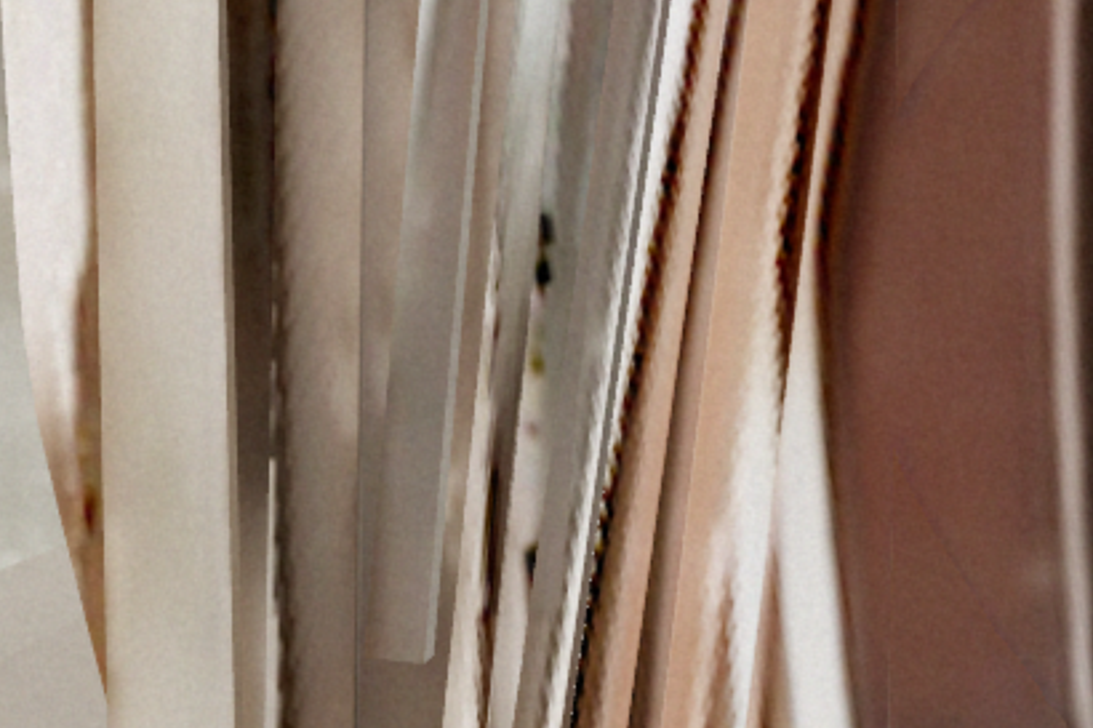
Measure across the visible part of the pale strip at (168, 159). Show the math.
Actual size ≈ 2.1 cm
Endpoints: (96, 161), (228, 158)
Size in pixels = √((228 − 96)² + (161 − 158)²) = 132 px
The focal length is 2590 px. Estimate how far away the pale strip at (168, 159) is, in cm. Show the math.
Distance from the camera = focal length × actual size / size in pixels = 2590 × 2.1 / 132 = 41.2 cm
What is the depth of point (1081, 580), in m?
0.412
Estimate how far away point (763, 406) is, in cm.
41.0
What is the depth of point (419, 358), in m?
0.384
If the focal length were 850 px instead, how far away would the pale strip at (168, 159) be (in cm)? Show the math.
Distance from the camera = focal length × actual size / size in pixels = 850 × 2.1 / 132 = 13.5 cm
